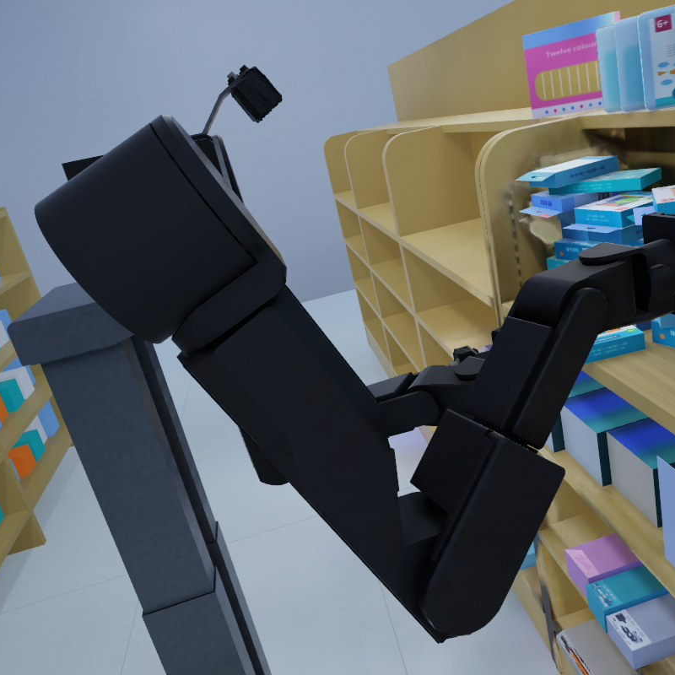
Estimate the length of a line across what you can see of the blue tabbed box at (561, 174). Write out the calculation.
Physical span ≈ 15.4 cm
Opposite edges: (529, 183), (617, 159)
Span in the image = √((617 − 529)² + (183 − 159)²) = 91 px
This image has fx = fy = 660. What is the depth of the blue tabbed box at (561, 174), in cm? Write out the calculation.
Depth = focal length × physical span / span in the image = 660 × 15.4 / 91 = 111.7 cm
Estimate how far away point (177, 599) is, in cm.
68.2
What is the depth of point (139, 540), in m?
0.653
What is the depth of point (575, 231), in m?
1.186
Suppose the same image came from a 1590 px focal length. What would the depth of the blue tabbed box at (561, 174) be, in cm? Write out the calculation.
Depth = focal length × physical span / span in the image = 1590 × 15.4 / 91 = 269.1 cm
